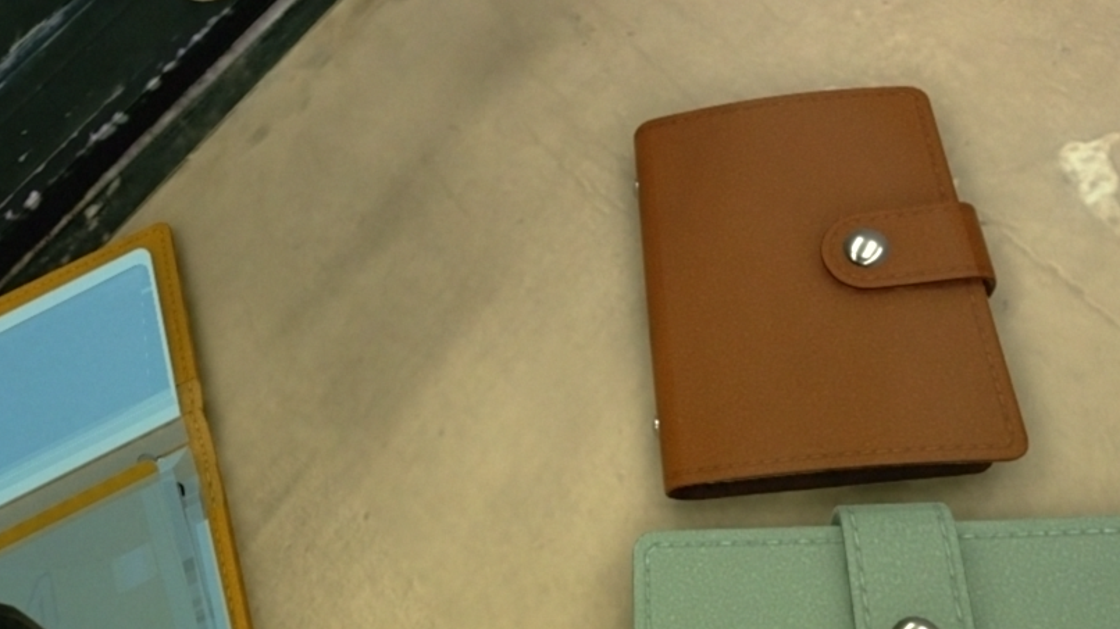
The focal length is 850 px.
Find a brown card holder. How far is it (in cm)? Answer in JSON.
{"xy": [780, 214], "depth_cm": 21.6}
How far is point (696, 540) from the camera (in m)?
0.175
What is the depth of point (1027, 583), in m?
0.160
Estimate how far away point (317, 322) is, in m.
0.253
